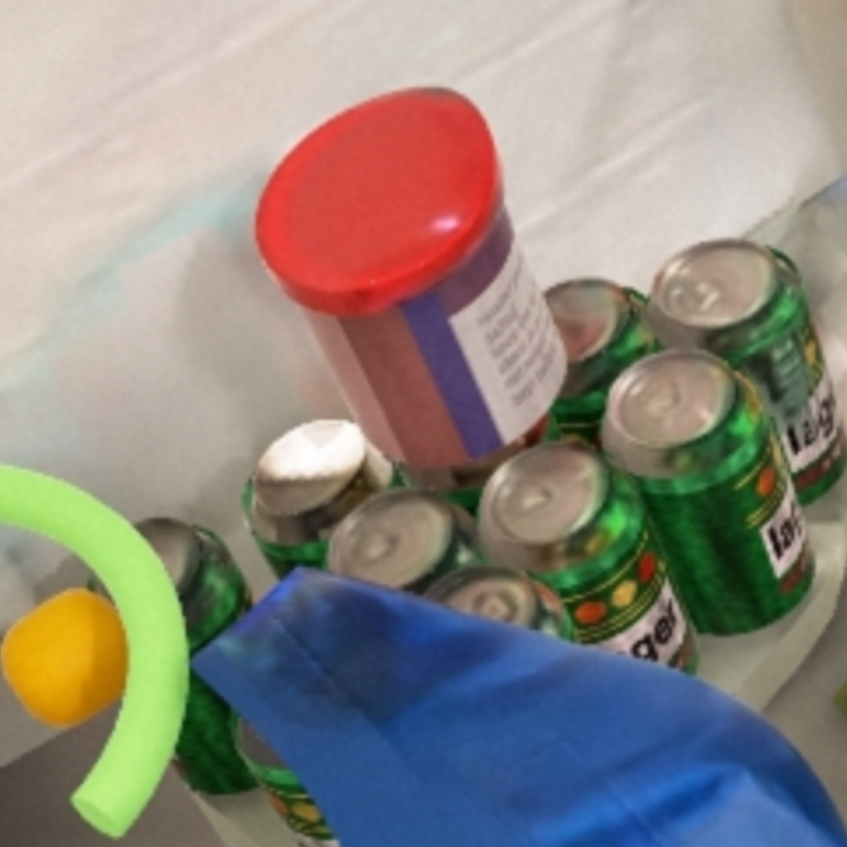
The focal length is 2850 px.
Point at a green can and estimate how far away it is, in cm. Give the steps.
Location: (722, 516)
Edge pixels: (650, 357), (780, 617)
Apparent span = sqrt((780 - 650)**2 + (617 - 357)**2) = 291 px
Physical span ~ 12.2 cm
Depth = focal length * physical span / apparent span = 2850 * 12.2 / 291 = 119.5 cm
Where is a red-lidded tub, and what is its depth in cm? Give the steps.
Location: (414, 358)
Edge pixels: (346, 402), (546, 308)
Apparent span = sqrt((546 - 346)**2 + (402 - 308)**2) = 221 px
Physical span ~ 8.8 cm
Depth = focal length * physical span / apparent span = 2850 * 8.8 / 221 = 113.5 cm
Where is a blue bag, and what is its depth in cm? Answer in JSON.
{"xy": [530, 834], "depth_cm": 87.9}
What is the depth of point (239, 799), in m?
1.219
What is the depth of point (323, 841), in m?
1.109
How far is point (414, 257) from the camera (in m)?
1.064
